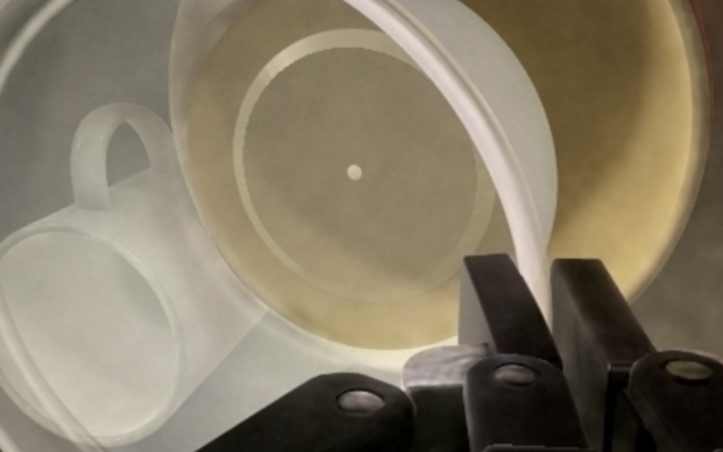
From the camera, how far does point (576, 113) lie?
1.142 feet

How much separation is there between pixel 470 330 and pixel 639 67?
18.5 centimetres

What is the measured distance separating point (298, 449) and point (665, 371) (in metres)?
0.05

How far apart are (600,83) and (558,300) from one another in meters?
0.19

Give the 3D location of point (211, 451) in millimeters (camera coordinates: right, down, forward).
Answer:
(-15, 22, 109)

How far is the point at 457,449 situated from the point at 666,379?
2.5 centimetres

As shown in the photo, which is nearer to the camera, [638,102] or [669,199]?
[669,199]

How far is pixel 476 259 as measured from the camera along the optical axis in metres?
0.17

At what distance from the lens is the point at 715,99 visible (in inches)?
14.21

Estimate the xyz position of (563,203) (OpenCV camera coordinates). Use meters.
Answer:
(0.063, -0.007, 0.348)

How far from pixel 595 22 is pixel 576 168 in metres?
0.04

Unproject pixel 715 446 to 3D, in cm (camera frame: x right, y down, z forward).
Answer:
(3.5, 2.2, 11.3)

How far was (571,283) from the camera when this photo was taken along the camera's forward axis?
158 mm

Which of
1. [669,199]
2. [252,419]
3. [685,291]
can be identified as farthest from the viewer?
[685,291]

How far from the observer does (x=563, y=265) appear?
0.540ft

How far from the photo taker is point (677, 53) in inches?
11.40

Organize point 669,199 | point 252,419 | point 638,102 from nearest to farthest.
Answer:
point 252,419, point 669,199, point 638,102

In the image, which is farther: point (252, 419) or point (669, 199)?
point (669, 199)

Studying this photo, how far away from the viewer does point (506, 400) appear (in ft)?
0.40

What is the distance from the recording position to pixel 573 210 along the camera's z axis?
0.34 meters

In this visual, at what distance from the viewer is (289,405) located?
118mm
